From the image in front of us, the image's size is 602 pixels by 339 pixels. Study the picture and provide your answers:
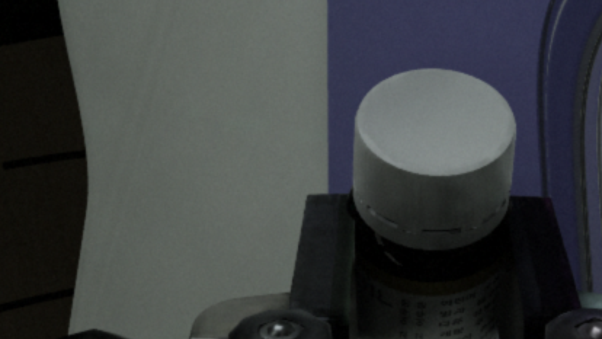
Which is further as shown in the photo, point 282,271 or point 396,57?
point 282,271

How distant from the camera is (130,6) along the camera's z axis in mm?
377

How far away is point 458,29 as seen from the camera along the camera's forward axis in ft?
1.020

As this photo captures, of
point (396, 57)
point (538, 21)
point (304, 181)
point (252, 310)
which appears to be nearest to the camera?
point (252, 310)

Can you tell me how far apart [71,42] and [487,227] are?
0.816 ft

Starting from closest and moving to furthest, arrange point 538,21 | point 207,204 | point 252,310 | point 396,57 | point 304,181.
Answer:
1. point 252,310
2. point 538,21
3. point 396,57
4. point 304,181
5. point 207,204

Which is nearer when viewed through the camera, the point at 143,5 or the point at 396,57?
the point at 396,57

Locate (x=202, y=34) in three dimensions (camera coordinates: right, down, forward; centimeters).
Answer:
(-2.8, -3.8, 36.2)

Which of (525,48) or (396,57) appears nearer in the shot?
(525,48)

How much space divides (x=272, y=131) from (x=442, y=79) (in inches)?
7.30

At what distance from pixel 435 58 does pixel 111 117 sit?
0.386 feet

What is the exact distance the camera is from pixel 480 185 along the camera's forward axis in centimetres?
16.2

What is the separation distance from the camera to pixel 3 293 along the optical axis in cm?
162.5

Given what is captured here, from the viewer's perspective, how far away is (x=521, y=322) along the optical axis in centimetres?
15.4

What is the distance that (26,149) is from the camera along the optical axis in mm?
1542

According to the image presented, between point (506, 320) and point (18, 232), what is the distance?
1.457m

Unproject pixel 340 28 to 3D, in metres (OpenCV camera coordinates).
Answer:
(0.010, -0.037, 0.332)

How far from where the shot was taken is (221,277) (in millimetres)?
378

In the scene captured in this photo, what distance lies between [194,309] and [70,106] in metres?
1.124

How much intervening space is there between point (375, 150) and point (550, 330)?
0.034 m

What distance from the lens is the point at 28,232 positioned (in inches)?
61.91

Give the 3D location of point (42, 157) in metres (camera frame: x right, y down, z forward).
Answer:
(-0.192, -0.009, 0.976)

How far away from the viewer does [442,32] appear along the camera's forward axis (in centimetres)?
31.4
